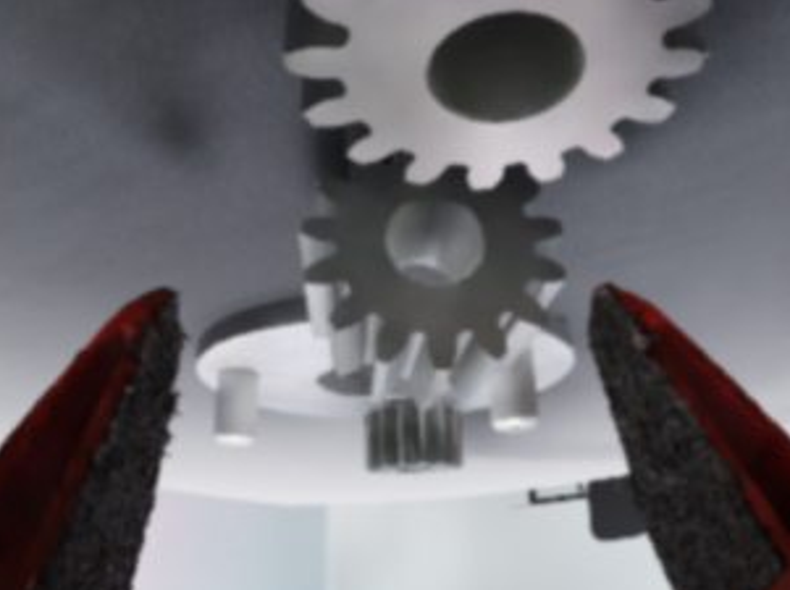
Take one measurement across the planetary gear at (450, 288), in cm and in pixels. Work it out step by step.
True size ≈ 4.0 cm
Edges: (302, 256), (545, 309)
Size in the image = √((545 − 302)² + (309 − 256)²) = 249 px
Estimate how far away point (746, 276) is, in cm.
16.4
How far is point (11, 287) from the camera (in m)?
0.169
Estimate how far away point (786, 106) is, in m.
0.096
